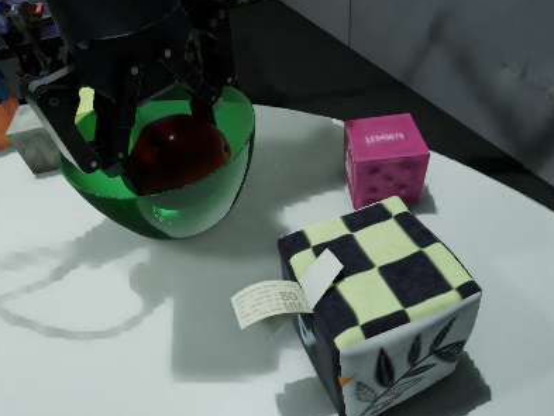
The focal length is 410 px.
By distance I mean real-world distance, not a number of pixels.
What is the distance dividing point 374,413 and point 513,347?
10.0 centimetres

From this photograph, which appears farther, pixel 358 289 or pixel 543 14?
pixel 543 14

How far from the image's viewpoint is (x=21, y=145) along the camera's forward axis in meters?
0.397

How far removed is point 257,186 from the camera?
37.6cm

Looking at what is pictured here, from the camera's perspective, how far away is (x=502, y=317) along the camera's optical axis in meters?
0.270

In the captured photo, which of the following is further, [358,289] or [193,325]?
[193,325]

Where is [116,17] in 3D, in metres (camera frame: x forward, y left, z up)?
(0.204, 0.084, 0.098)

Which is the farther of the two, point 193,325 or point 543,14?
point 543,14

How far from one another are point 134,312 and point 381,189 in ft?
0.701

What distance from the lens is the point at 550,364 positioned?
0.248 m

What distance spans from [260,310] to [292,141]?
0.253 metres

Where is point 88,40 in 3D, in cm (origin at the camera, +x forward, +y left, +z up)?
(21.9, 10.6, 9.3)

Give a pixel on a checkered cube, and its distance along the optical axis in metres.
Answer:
[398, 325], 0.188 metres

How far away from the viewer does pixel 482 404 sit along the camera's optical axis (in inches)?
9.31

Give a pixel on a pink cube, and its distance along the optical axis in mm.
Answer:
(395, 155), 307 mm

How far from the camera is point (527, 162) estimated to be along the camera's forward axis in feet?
4.519

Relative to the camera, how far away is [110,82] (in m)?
0.239

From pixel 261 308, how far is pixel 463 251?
0.183 m

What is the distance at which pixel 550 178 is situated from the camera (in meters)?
1.323
